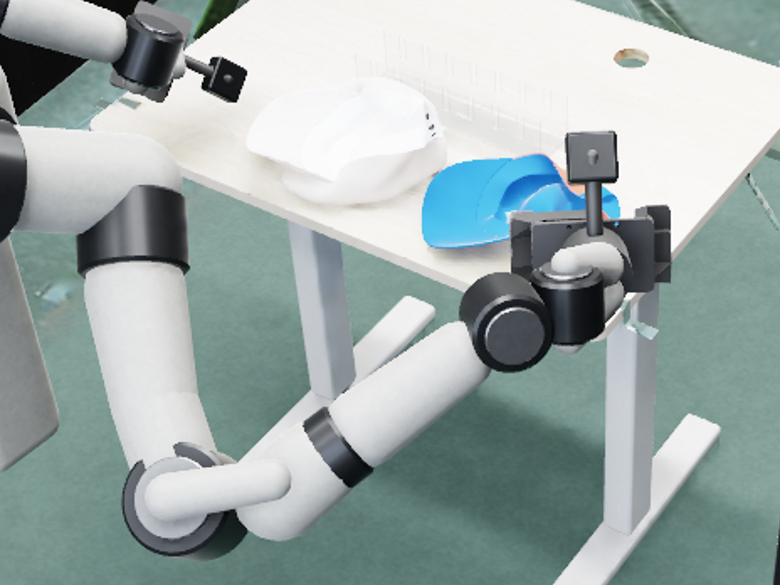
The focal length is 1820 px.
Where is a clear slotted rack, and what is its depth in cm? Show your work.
Pixel: (479, 103)
Edge pixels: (457, 132), (482, 64)
Apparent size = √((482 - 457)² + (132 - 64)²) = 72 px
Physical size ≈ 9.6 cm
Depth = focal length · physical size / apparent size = 1820 · 9.6 / 72 = 242.7 cm
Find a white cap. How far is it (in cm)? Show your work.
Pixel: (323, 126)
Edge pixels: (274, 159), (441, 124)
Apparent size = √((441 - 274)² + (159 - 124)²) = 171 px
Physical size ≈ 21.5 cm
Depth = focal length · physical size / apparent size = 1820 · 21.5 / 171 = 228.8 cm
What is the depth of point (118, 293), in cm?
141.0
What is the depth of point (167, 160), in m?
1.450
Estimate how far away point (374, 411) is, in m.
1.369
